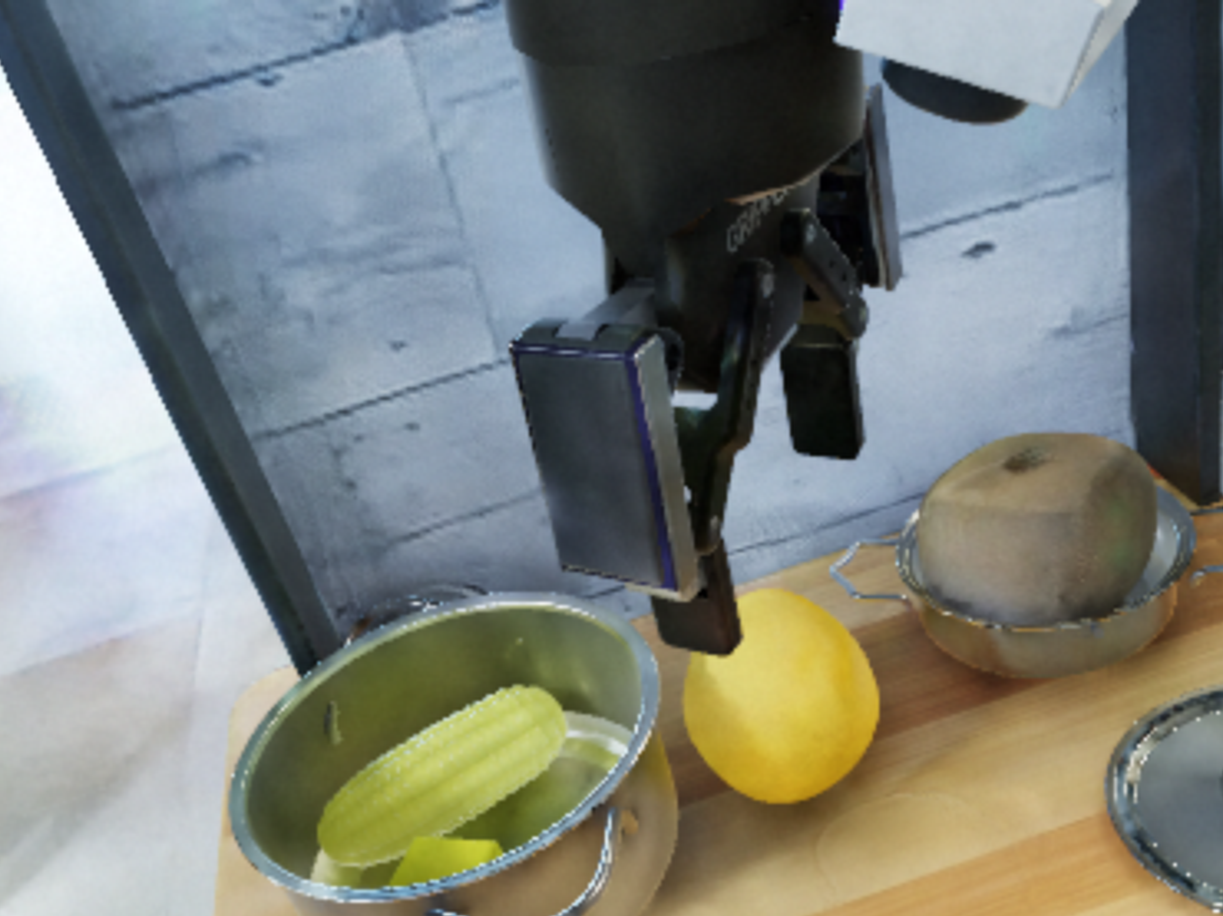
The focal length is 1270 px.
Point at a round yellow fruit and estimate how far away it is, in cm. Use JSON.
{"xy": [755, 709], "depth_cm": 38.0}
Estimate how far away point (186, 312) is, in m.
0.411
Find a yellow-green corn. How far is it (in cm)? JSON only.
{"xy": [500, 732], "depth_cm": 42.4}
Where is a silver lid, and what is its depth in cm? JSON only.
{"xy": [1204, 795], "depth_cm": 37.0}
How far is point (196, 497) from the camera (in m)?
2.080
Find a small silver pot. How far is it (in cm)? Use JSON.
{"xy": [996, 646], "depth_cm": 42.4}
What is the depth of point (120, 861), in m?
1.376
